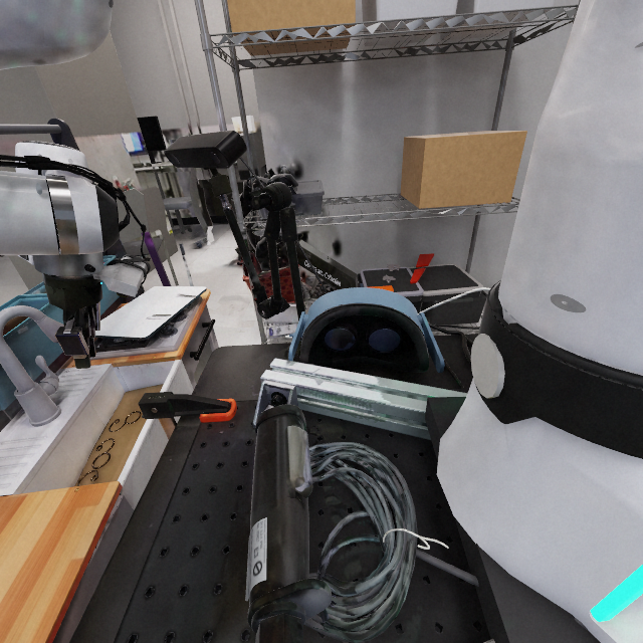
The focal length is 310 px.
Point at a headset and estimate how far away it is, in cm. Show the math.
Position in the image: (401, 345)
Edge pixels: (297, 324), (431, 332)
Size in pixels = sqrt((431 - 297)^2 + (332 - 324)^2) = 134 px
True size: about 17.5 cm
Depth = focal length * true size / size in pixels = 310 * 17.5 / 134 = 40.5 cm
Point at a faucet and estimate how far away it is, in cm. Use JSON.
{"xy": [12, 311], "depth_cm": 54.9}
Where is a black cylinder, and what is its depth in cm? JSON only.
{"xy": [275, 516], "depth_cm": 21.6}
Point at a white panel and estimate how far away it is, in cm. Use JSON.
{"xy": [124, 326], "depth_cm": 82.5}
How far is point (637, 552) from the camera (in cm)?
13.0
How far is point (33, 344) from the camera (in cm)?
64.2
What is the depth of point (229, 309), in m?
2.20
